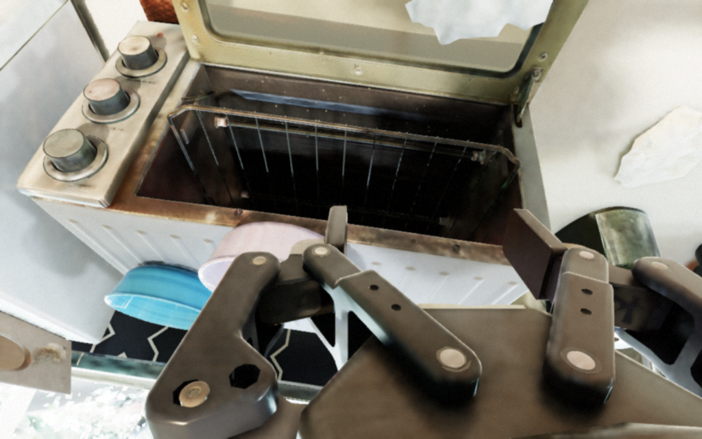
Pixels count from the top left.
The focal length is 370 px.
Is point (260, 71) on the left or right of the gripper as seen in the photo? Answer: Relative to the gripper, point (260, 71) is on the left.
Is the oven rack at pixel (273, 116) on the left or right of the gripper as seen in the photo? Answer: Relative to the gripper, the oven rack at pixel (273, 116) is on the left.
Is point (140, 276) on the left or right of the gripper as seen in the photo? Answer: Relative to the gripper, point (140, 276) is on the left.
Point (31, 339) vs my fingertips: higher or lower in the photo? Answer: Point (31, 339) is lower in the photo.
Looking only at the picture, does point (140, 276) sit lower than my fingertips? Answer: Yes.
